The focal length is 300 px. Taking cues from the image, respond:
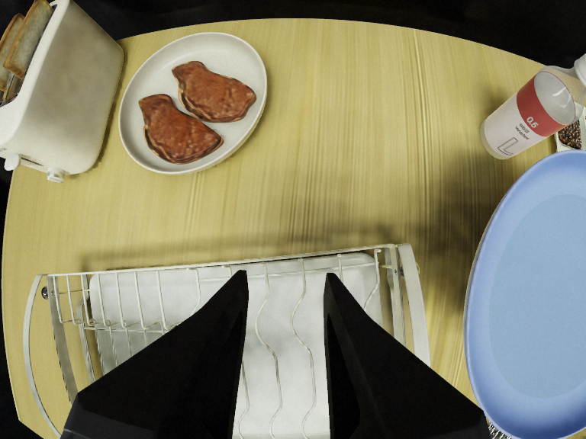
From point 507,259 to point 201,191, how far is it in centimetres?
33.0

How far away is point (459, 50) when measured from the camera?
13.75 inches

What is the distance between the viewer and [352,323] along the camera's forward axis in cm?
7.1

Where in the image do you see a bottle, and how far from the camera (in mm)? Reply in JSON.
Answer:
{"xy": [523, 126], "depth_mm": 239}

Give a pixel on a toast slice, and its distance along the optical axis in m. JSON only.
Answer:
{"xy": [20, 44], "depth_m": 0.202}

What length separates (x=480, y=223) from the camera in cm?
32.2

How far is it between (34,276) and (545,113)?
29.13 inches

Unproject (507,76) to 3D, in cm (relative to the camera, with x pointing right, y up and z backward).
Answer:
(33.0, 22.1, -33.9)

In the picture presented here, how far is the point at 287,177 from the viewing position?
35.0 cm

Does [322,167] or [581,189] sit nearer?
[581,189]

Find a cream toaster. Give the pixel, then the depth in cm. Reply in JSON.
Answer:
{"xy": [87, 59], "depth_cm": 30.1}

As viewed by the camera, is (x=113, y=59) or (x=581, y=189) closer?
(x=581, y=189)

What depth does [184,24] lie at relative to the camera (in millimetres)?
506

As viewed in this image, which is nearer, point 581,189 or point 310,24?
point 581,189

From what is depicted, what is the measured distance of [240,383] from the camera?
0.314m

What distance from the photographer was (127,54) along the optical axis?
0.400 m

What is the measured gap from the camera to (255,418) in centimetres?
30.8

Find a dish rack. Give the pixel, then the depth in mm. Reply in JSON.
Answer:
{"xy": [53, 296], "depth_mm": 281}

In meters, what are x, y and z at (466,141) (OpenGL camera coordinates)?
(0.227, 0.102, -0.335)

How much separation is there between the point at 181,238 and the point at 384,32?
405 mm

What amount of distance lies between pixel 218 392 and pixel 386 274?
0.910ft
